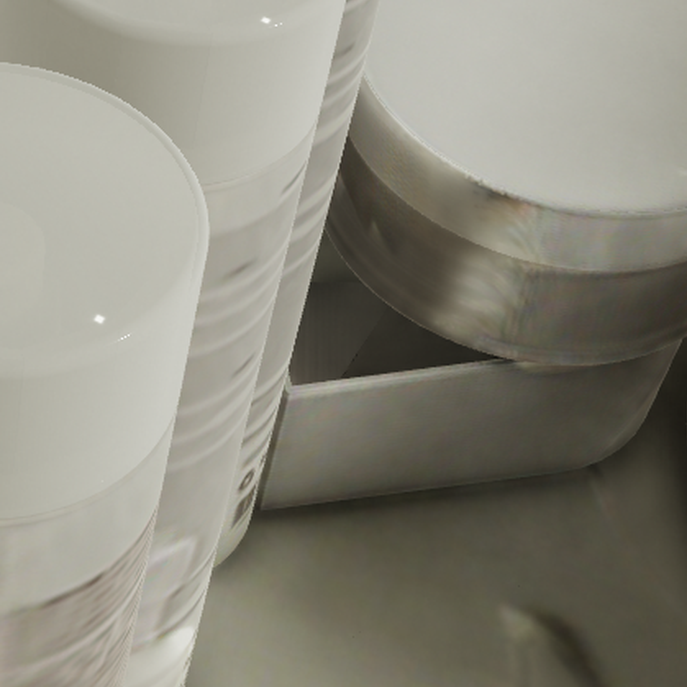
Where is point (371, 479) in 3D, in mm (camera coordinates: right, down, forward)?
(6, 29, 415)

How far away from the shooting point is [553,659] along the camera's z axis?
40.2 centimetres

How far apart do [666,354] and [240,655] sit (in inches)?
4.47

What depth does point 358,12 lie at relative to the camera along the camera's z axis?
29.6 cm

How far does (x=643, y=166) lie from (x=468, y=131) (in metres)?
0.034

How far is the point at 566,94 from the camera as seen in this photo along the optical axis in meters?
0.387

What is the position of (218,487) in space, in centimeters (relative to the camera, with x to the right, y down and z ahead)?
(-2.0, 2.3, 30.6)

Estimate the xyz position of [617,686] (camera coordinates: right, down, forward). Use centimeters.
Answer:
(5.5, 7.0, 40.1)

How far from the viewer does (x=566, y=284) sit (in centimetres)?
38.1

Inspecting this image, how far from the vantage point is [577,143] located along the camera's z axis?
0.378 m

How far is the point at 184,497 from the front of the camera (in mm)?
297

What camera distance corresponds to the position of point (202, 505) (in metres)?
0.304

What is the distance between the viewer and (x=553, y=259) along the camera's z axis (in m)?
0.376

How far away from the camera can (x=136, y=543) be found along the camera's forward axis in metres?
0.229
